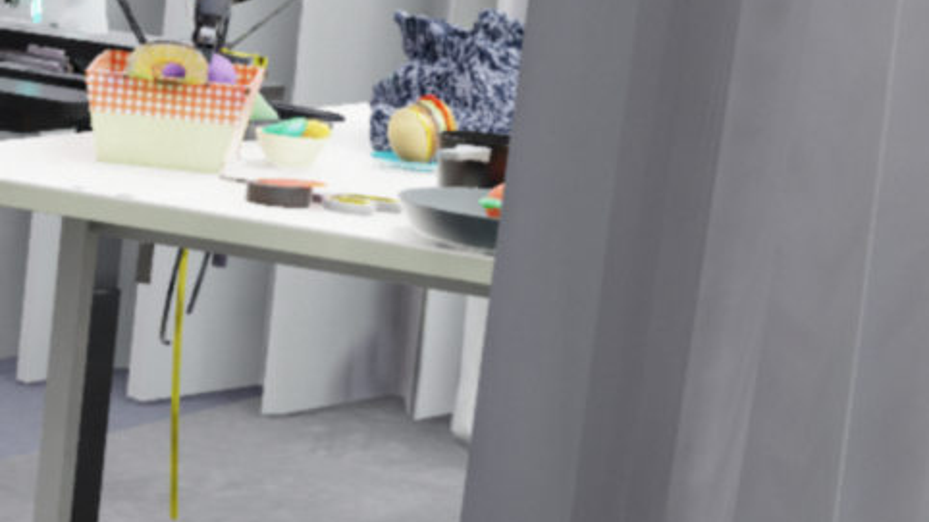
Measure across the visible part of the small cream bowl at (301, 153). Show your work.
True size ≈ 6.5 cm
Edges: (260, 145), (319, 155)
Size in pixels = √((319 - 260)² + (155 - 145)²) = 60 px
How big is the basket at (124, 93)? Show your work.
True size ≈ 18.1 cm
Edges: (88, 96), (250, 113)
Size in pixels = √((250 - 88)² + (113 - 96)²) = 163 px
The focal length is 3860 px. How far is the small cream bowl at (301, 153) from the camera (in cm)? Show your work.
Distance = focal length · true size / size in pixels = 3860 · 6.5 / 60 = 418.2 cm
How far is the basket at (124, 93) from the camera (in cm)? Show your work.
Distance = focal length · true size / size in pixels = 3860 · 18.1 / 163 = 428.6 cm
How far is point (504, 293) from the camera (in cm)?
218.6
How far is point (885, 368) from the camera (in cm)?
277.6
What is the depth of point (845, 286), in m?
2.576
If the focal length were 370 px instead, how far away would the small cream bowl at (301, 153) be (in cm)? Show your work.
Distance = focal length · true size / size in pixels = 370 · 6.5 / 60 = 40.1 cm
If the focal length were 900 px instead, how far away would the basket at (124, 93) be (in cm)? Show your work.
Distance = focal length · true size / size in pixels = 900 · 18.1 / 163 = 99.9 cm
